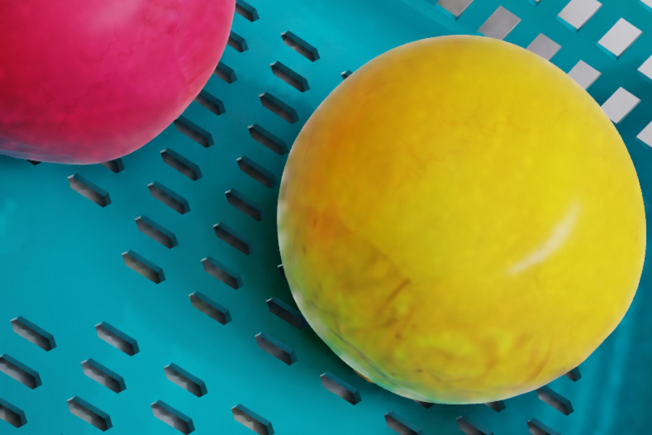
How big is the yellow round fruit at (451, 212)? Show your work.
Physical size ≈ 6.8 cm
Endpoints: (331, 92), (591, 352)
Size in the image = √((591 - 331)² + (352 - 92)²) = 368 px
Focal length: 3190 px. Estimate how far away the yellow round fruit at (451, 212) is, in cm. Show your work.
Depth = focal length × physical size / size in the image = 3190 × 6.8 / 368 = 58.9 cm
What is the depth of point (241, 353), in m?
0.595
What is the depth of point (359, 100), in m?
0.581
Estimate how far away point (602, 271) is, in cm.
57.8
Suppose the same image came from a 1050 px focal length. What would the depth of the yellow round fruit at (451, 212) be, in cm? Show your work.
Depth = focal length × physical size / size in the image = 1050 × 6.8 / 368 = 19.4 cm
